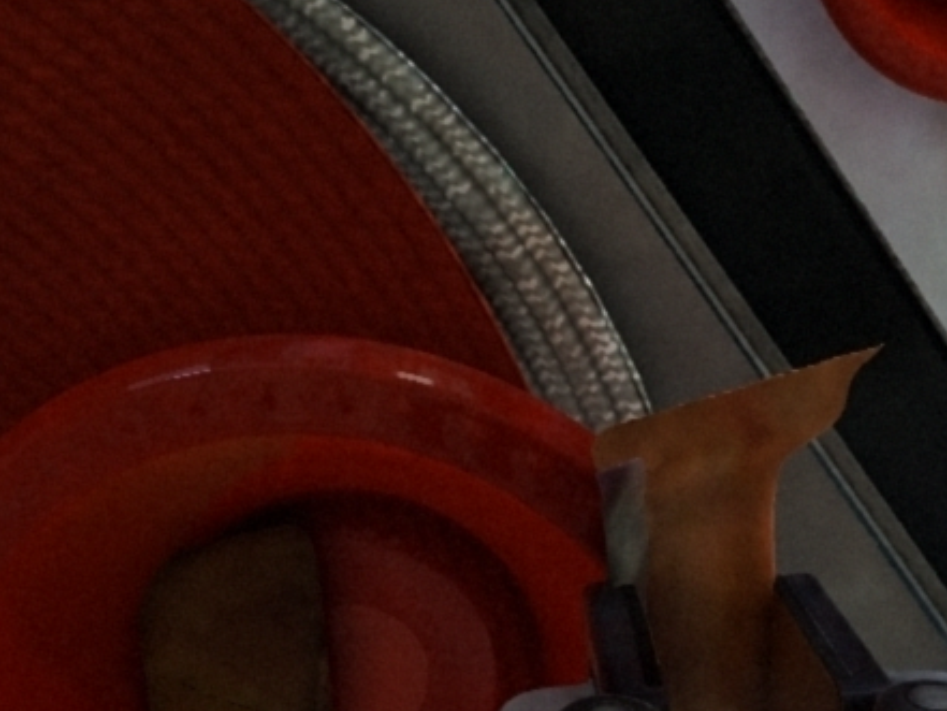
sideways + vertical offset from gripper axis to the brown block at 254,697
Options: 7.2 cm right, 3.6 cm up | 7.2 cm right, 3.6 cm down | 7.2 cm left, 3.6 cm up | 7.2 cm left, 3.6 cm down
7.2 cm left, 3.6 cm down
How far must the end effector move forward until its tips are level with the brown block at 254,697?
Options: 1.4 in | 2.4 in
2.4 in
